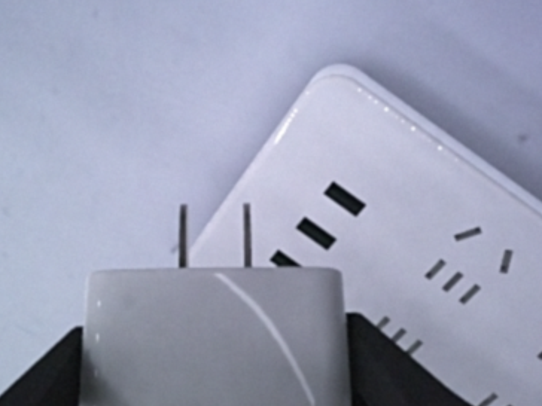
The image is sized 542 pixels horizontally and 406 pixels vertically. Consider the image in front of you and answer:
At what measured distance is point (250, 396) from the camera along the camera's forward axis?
96 mm

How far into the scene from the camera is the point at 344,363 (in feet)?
0.334

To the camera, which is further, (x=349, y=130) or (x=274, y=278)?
(x=349, y=130)

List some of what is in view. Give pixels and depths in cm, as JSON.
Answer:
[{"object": "white usb charger plug", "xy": [203, 353], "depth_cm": 9.8}]

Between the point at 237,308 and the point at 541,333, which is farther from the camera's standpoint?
the point at 541,333

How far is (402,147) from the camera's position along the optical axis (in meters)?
0.170

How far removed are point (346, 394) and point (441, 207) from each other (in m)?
0.088

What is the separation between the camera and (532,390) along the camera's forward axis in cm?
18.9

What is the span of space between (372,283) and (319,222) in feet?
0.084

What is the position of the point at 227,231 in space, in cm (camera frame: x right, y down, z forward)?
(-1.4, 0.9, 18.7)

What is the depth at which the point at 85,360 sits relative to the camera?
0.100m

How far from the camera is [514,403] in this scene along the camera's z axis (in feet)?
0.628

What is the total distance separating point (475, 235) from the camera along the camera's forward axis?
0.175 meters

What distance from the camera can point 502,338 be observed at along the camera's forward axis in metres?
0.185

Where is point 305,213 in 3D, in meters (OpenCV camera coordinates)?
(0.010, 0.003, 0.181)
